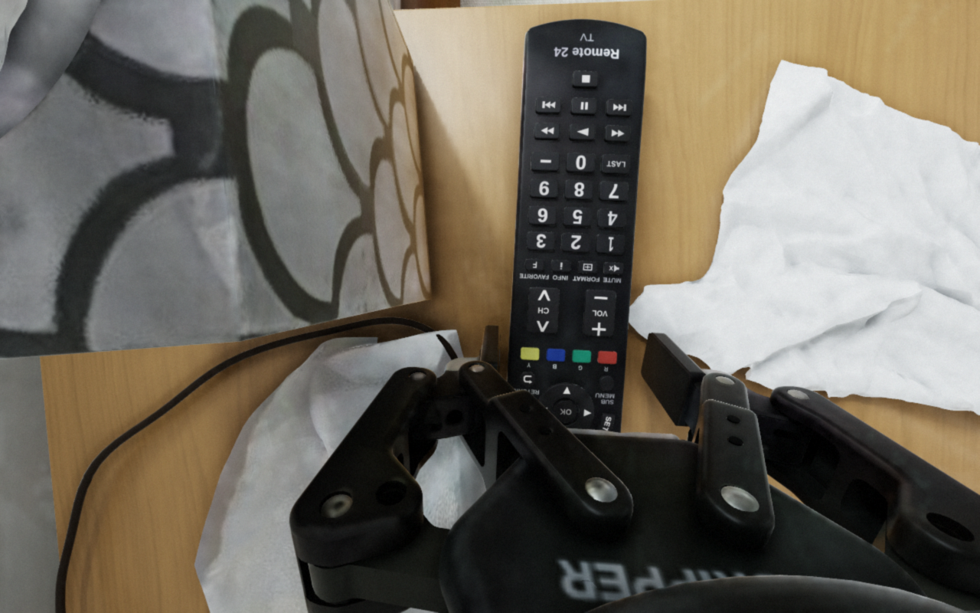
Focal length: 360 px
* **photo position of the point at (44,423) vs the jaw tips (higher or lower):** lower
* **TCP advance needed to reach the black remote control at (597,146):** 0.007 m
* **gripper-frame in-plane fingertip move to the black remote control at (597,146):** right: 0.006 m; up: 0.084 m
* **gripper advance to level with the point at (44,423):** 0.013 m
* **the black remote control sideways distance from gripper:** right: 0.006 m
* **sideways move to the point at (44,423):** left: 0.300 m
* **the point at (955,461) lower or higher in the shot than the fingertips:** lower
